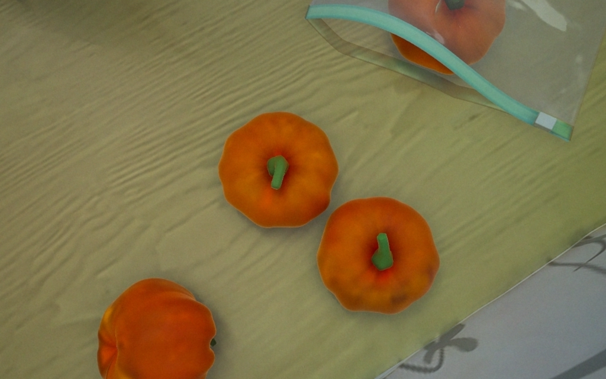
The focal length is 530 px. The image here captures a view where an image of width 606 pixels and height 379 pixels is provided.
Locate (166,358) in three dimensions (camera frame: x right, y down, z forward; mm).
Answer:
(-82, 102, 321)

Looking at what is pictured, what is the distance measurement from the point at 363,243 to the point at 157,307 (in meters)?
0.135

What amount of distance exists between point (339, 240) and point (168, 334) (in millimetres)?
121

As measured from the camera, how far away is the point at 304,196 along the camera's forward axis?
0.351 meters

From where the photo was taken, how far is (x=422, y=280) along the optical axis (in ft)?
1.139

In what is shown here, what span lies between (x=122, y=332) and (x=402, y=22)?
0.266 meters

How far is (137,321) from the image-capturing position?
32.2 centimetres

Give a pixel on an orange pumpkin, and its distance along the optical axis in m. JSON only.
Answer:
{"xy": [372, 265], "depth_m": 0.349}

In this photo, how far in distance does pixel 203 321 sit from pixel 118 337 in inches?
2.04

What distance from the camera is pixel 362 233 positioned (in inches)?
13.65

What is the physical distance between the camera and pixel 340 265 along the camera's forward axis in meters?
0.347

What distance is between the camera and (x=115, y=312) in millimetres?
336

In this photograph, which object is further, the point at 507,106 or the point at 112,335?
the point at 507,106

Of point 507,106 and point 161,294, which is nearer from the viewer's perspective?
point 161,294

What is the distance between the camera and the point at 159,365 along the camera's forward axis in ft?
1.046

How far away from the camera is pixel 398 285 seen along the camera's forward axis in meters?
0.344

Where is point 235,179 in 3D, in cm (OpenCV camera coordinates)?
(-4.4, -0.7, 35.2)

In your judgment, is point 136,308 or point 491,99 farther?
point 491,99
